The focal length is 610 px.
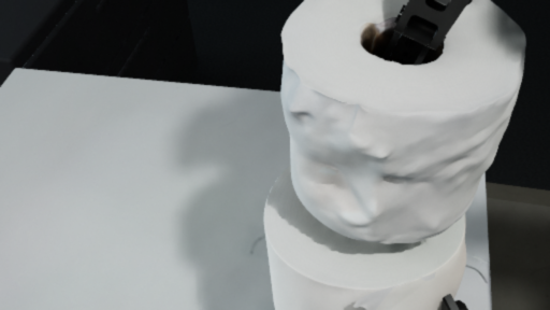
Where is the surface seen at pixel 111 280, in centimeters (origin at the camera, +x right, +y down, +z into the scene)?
(-20.1, 15.3, 74.8)

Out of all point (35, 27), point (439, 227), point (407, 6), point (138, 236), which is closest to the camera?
point (407, 6)

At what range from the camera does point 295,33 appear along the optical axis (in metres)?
0.338

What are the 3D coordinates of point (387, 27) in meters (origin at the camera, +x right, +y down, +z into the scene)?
(0.065, -0.074, 0.353)

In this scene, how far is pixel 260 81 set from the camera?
84.74 inches

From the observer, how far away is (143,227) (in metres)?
0.801

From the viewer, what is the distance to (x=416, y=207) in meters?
0.341

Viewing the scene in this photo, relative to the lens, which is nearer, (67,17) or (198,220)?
(198,220)

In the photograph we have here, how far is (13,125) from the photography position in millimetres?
954

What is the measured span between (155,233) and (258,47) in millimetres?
1579

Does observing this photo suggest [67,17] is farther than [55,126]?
Yes

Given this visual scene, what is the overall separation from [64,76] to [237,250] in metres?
0.477

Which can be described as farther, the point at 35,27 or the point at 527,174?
the point at 527,174

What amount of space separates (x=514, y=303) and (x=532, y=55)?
1027mm

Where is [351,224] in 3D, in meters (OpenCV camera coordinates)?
(0.044, 0.040, 0.348)

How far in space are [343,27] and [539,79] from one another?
195.2 cm

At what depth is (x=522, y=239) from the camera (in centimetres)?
164.2

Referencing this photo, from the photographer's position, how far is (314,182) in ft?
1.165

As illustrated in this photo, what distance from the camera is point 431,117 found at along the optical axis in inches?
11.43

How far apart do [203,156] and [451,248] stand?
1.777 feet

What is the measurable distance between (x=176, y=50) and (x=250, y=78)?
319 millimetres

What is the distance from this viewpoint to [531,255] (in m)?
1.606

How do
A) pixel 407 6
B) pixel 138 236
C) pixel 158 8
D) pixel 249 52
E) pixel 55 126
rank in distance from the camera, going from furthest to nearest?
1. pixel 249 52
2. pixel 158 8
3. pixel 55 126
4. pixel 138 236
5. pixel 407 6
